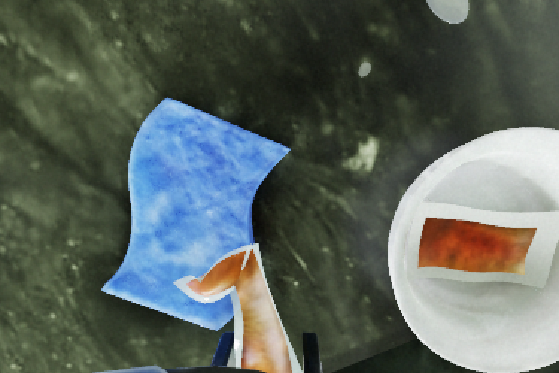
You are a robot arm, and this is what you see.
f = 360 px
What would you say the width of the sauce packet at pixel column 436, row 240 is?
42mm
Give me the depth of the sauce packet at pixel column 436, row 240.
204mm
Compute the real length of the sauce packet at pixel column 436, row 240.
84mm
